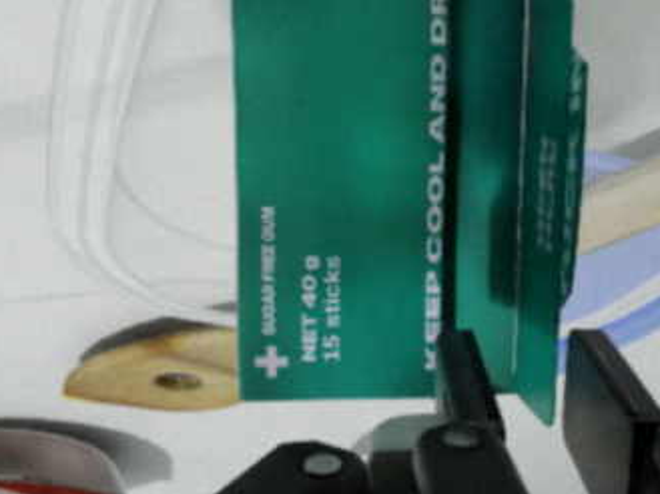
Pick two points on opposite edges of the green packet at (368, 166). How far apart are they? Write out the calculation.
Physical span ≈ 6.2 cm
Edge pixels: (235, 157), (581, 182)
Apparent span = √((581 - 235)² + (182 - 157)²) = 347 px
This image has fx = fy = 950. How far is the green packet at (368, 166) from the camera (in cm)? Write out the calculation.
Depth = focal length · physical span / apparent span = 950 · 6.2 / 347 = 17.0 cm
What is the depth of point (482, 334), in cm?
19.3
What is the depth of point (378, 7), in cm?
17.5
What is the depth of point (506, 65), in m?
0.185
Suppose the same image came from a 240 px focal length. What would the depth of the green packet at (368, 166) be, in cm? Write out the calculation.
Depth = focal length · physical span / apparent span = 240 · 6.2 / 347 = 4.3 cm
